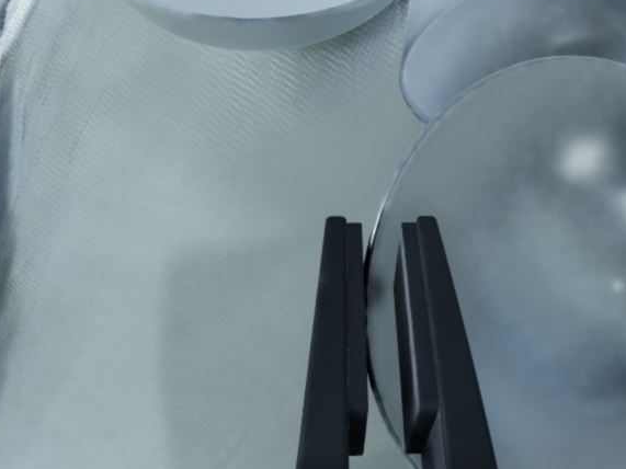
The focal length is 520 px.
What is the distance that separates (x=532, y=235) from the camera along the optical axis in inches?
5.76

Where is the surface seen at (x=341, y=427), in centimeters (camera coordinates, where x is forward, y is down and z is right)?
(7.4, 2.9, 0.4)

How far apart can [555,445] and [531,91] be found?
9.6 cm

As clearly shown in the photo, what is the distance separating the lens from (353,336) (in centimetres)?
8.6

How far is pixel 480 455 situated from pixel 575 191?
3.93 inches

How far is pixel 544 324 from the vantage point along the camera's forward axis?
14.6 centimetres

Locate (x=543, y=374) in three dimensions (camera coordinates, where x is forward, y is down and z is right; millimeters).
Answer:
(141, 42, 67)

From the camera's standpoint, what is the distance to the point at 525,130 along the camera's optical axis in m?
0.130

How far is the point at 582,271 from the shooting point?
0.146m

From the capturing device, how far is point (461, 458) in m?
0.069

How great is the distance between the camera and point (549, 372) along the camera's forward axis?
0.141m

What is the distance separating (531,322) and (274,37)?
0.110m

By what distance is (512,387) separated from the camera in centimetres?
13.8

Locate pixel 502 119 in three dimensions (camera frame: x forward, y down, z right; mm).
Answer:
(124, -29, 48)

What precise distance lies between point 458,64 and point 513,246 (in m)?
0.057

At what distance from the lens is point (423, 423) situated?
3.16 inches

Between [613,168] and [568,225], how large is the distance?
22 mm
